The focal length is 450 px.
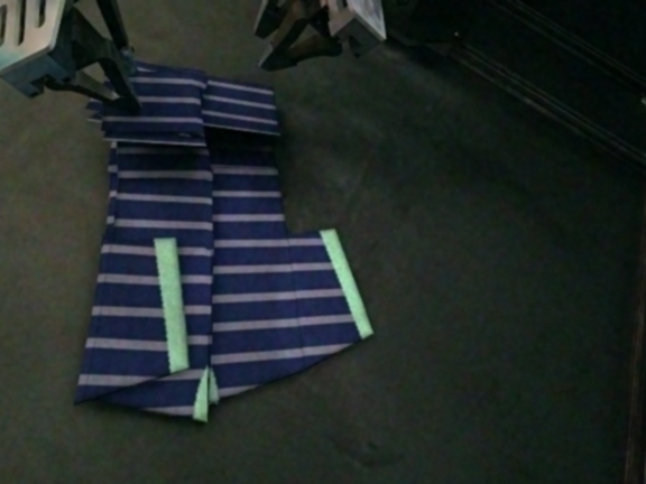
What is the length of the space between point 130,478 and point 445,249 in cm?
35.5

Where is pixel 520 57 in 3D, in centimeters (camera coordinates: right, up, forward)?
(29.2, 27.3, 68.3)

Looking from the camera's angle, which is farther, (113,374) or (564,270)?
(564,270)

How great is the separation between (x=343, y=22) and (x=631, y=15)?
0.570m

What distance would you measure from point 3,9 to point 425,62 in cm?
48.2

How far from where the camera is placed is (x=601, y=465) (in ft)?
1.432

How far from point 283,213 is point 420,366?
0.192 metres

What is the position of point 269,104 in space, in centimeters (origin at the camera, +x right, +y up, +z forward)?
(-5.4, 13.7, 45.0)

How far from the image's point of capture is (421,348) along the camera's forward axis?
1.408 ft

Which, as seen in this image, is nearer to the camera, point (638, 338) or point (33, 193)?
point (33, 193)

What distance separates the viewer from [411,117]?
0.557 metres

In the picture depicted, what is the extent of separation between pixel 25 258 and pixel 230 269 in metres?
0.163

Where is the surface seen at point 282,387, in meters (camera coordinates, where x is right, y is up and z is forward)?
(-0.034, -0.120, 0.375)

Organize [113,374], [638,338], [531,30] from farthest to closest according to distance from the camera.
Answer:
[531,30]
[638,338]
[113,374]

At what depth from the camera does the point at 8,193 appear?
1.216ft

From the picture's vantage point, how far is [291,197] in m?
0.455

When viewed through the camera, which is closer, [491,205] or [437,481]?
[437,481]

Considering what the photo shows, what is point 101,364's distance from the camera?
324mm

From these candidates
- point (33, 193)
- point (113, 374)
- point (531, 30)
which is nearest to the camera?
point (113, 374)

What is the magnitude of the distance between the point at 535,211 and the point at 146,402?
1.547ft

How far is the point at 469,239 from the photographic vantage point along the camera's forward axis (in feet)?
1.653

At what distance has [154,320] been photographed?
0.347m

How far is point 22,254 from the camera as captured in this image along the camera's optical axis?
0.354 m
